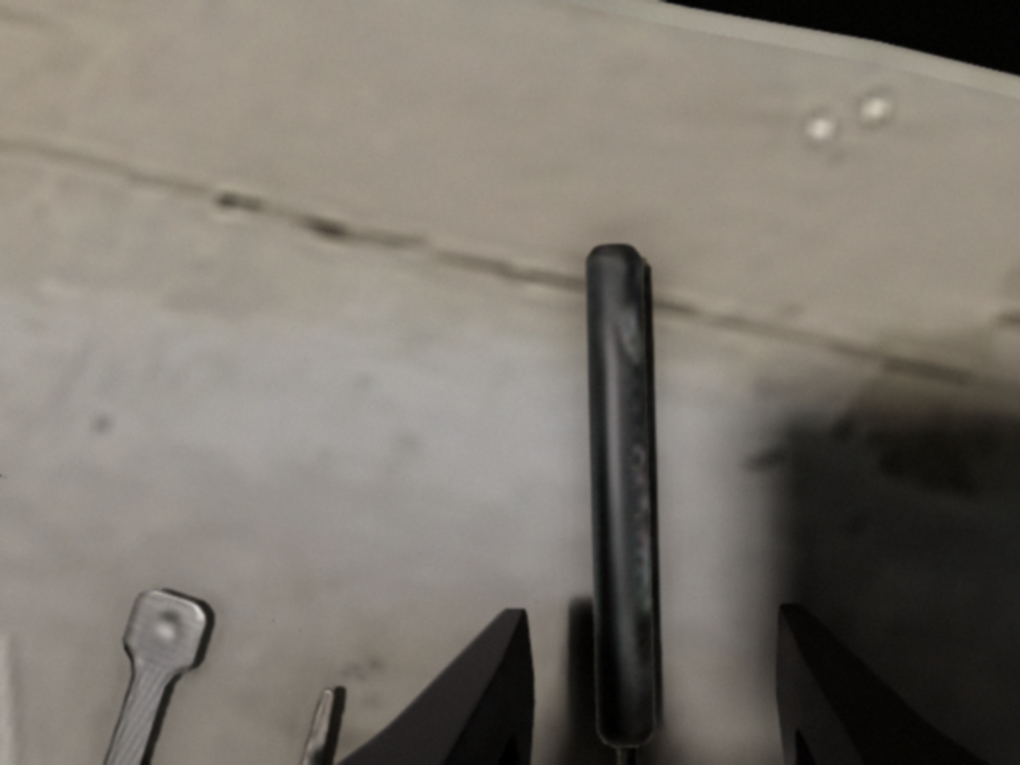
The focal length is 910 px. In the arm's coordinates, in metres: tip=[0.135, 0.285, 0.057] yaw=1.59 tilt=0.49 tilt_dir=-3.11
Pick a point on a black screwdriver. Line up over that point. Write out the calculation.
Black screwdriver: at (619, 486)
Spot straight below the gripper: (654, 602)
Error right in the image ≈ -0.004 m
Error up in the image ≈ 0.018 m
Image right, in the arm's axes = (cos(yaw), sin(yaw)) = (cos(1.59), sin(1.59)) = (-0.019, 1.000)
Image up, in the arm's axes = (-sin(yaw), cos(yaw)) = (-1.000, -0.019)
Move = error right × image right + error up × image up = -0.004 × (-0.019, 1.000) + 0.018 × (-1.000, -0.019) = (-0.018, -0.004) m
Target = tip + move = (0.135, 0.285) + (-0.018, -0.004) = (0.117, 0.281) m
Length of the move = √((-0.018)² + (-0.004)²) = 0.018 m
Lined up already (within 0.02 m)? 0.018 < 0.02, so yes
